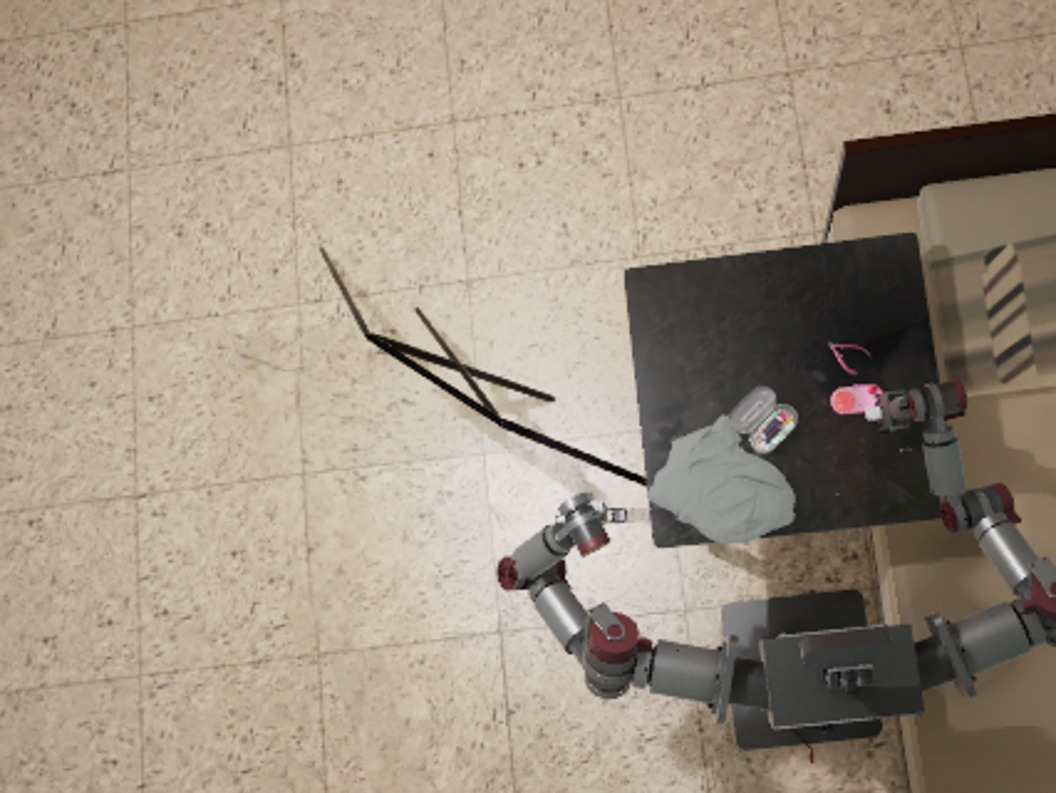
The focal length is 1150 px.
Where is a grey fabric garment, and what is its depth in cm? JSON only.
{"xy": [700, 464], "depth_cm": 272.7}
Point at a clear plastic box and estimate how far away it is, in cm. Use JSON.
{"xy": [764, 402], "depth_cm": 272.3}
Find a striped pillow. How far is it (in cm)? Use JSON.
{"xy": [997, 241], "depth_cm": 294.0}
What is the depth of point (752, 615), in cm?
338.8
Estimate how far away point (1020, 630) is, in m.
2.126
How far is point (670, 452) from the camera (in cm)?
274.6
